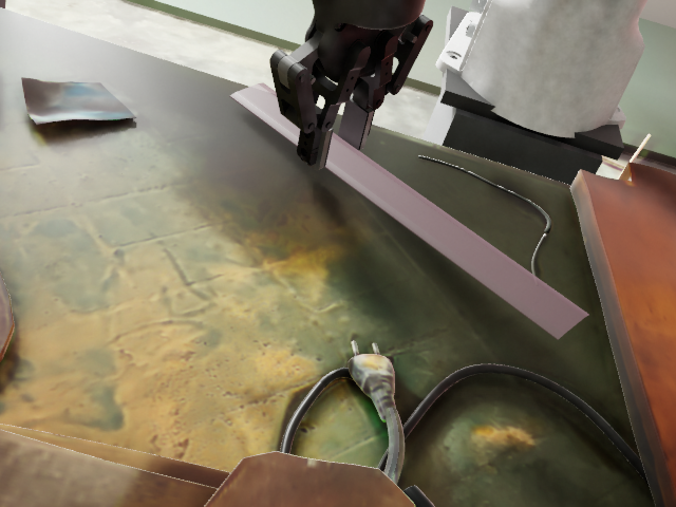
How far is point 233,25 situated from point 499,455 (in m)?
2.051

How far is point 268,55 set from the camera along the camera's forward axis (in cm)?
235.2

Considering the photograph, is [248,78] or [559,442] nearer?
[559,442]

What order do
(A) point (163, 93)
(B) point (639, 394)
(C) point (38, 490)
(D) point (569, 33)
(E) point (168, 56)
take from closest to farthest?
(C) point (38, 490)
(B) point (639, 394)
(A) point (163, 93)
(D) point (569, 33)
(E) point (168, 56)

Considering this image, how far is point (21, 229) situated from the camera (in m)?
0.518

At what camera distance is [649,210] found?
0.687 metres

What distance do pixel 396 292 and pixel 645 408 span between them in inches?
6.49

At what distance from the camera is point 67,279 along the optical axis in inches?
19.59

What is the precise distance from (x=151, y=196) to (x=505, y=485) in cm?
28.3

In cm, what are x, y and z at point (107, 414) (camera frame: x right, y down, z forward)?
(-11.4, 8.0, 43.5)

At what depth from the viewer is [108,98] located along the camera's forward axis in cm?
64.4

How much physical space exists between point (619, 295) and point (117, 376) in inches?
12.77

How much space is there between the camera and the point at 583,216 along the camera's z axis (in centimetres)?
68.5

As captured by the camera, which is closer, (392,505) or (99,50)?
(392,505)

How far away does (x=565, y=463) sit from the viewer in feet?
1.644

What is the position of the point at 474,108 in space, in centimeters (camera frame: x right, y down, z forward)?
(12.3, -13.0, 80.1)

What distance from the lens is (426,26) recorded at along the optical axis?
620mm
